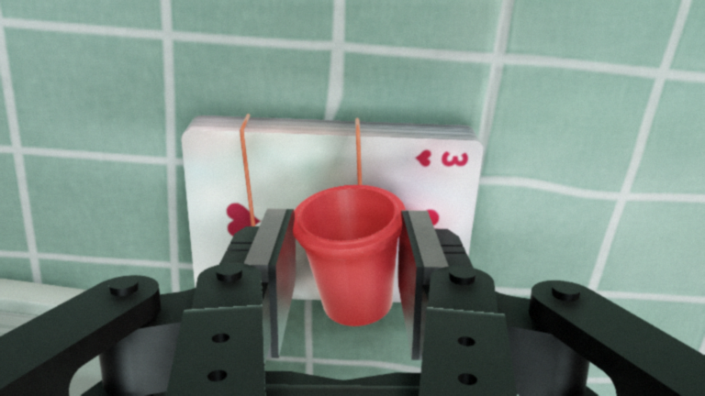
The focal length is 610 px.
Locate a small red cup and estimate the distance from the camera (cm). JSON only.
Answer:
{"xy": [366, 229], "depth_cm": 17.4}

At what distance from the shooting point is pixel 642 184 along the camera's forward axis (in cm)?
18.6

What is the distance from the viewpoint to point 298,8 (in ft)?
0.55

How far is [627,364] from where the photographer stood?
9.2 centimetres

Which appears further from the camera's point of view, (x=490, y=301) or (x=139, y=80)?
(x=139, y=80)

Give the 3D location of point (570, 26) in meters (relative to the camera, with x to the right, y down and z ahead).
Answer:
(0.060, -0.047, 0.168)

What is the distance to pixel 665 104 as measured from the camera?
6.90 inches

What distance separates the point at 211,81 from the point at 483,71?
0.256ft

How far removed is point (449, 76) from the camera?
0.17 metres

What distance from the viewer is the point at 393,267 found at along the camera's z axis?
16.3cm

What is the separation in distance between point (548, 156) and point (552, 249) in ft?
0.11

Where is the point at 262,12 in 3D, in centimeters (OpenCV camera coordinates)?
(-2.5, -5.1, 16.7)

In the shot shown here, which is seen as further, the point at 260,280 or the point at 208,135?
the point at 208,135

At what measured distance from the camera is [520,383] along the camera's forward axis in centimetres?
11.3

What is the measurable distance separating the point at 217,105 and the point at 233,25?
0.079 feet

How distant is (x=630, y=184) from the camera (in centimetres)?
18.6

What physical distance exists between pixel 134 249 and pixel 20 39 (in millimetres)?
71
